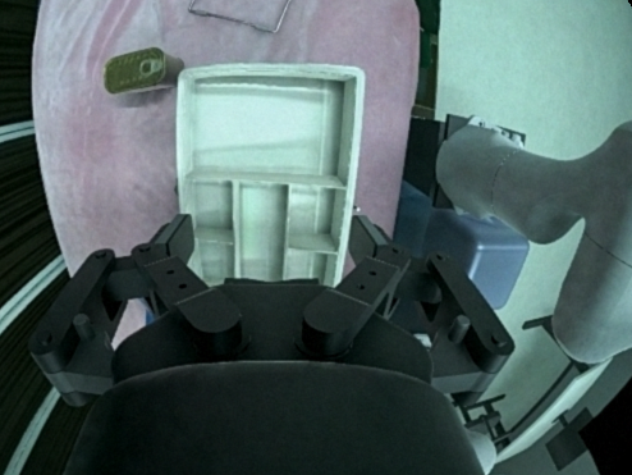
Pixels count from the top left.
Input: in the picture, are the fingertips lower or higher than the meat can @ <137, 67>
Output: lower
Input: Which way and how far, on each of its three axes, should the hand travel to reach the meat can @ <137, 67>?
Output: 0.179 m left / 0.134 m up / 0.227 m forward
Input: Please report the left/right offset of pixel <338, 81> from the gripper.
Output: 0.055 m right
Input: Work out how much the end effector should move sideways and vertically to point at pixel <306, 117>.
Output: 0.029 m right / 0.055 m up
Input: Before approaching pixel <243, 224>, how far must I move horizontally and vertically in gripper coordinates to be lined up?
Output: 0.026 m left / 0.041 m down
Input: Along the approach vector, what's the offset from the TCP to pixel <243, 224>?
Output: 0.098 m
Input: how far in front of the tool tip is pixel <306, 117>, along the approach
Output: 0.096 m
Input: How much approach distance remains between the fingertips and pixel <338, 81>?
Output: 0.095 m
